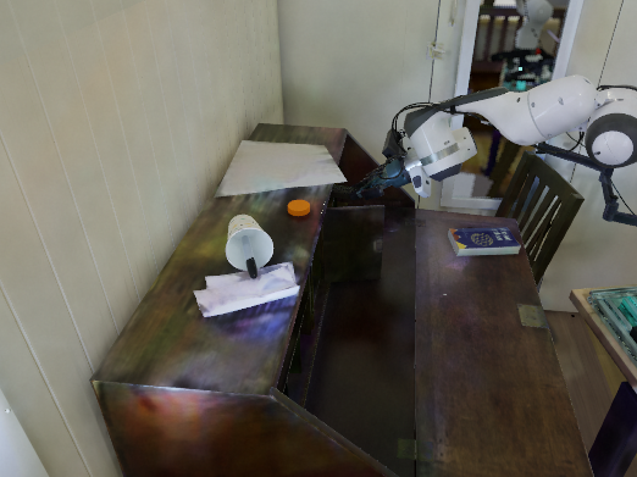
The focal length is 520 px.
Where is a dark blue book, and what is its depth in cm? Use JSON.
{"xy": [487, 244], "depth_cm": 151.6}
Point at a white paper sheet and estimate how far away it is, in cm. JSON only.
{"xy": [243, 173], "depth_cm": 132.2}
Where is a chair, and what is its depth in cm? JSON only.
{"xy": [563, 190], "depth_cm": 179.7}
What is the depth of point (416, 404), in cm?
106.7
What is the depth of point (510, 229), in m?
1.646
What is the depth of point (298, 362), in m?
1.100
